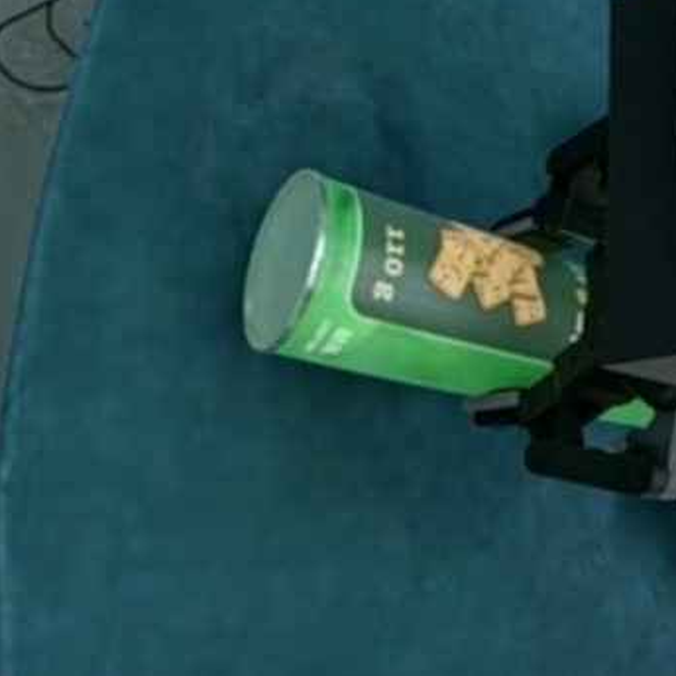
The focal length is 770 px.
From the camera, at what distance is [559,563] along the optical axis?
0.374 meters

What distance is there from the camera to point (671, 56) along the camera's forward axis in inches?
5.60

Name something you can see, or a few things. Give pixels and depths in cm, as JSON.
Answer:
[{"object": "green chips can", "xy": [319, 305], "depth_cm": 24.1}]

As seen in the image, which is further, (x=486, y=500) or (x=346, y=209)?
(x=486, y=500)

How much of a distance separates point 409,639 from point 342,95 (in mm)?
247

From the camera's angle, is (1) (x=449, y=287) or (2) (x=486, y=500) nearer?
(1) (x=449, y=287)

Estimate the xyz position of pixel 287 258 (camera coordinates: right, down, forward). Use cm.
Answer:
(-1.7, -2.7, 26.5)

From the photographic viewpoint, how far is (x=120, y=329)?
283 millimetres

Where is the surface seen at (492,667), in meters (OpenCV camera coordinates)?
(0.068, 0.160, 0.346)

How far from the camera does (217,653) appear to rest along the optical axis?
0.935 feet

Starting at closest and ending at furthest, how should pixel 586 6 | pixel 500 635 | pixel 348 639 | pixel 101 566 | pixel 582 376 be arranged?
1. pixel 582 376
2. pixel 101 566
3. pixel 348 639
4. pixel 500 635
5. pixel 586 6

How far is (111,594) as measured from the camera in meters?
0.269

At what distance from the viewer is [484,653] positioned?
13.58 inches

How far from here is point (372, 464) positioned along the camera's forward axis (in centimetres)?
32.9

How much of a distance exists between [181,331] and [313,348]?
66mm

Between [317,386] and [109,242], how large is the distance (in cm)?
10.2

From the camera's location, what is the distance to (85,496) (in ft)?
0.884

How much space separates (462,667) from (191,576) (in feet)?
0.453
